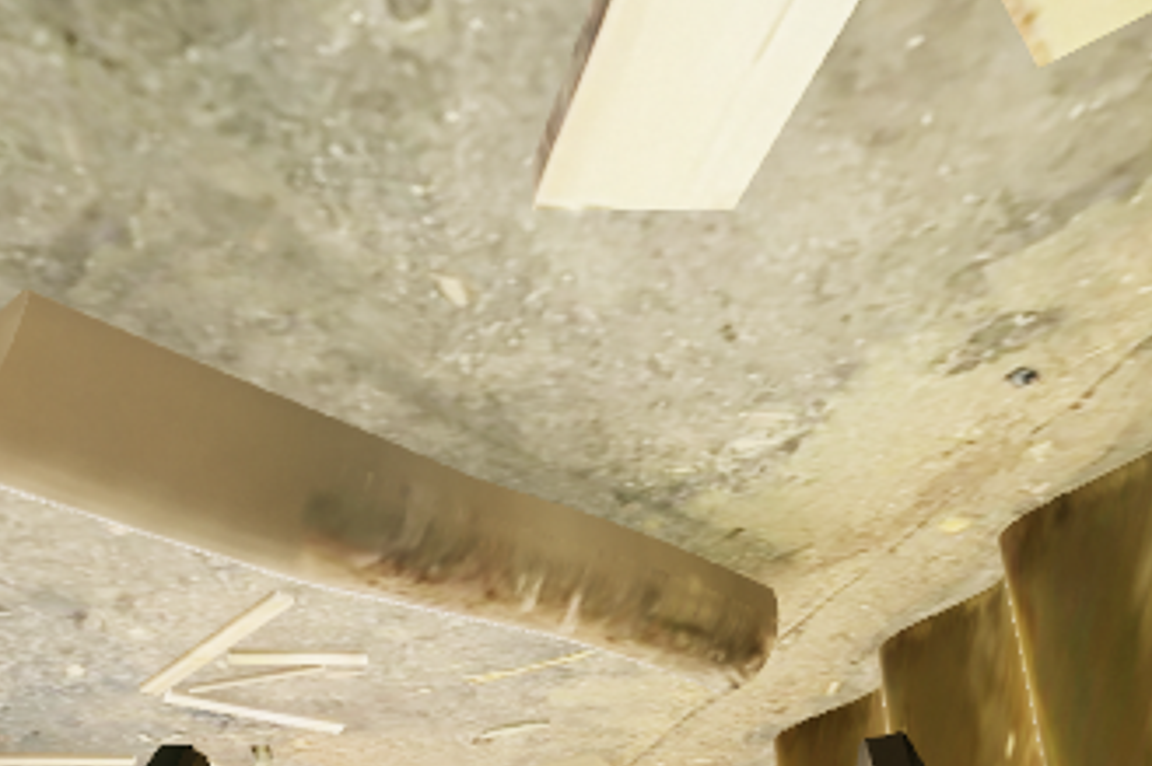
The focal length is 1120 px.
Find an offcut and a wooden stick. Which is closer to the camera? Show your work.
Offcut: at (681, 75), depth ≈ 16.7 cm
Wooden stick: at (194, 459), depth ≈ 21.3 cm
Depths: 16.7 < 21.3
Closer: offcut
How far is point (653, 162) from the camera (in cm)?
18.0
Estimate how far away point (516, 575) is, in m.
0.260
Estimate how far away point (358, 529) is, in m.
0.235
